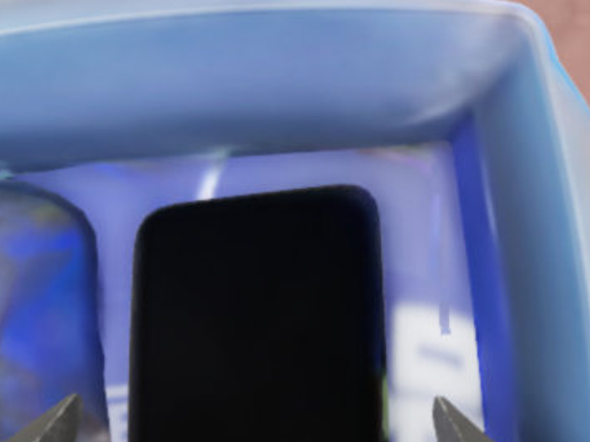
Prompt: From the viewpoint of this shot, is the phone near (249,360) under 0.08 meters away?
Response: no

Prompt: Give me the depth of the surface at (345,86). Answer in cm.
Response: 17.2 centimeters

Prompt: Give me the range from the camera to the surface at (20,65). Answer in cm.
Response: 14.9 centimeters

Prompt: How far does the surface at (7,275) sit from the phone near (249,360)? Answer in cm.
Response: 7.5 centimeters

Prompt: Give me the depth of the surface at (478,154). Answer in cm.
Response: 18.1 centimeters

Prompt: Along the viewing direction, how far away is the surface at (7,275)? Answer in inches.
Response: 6.7 inches

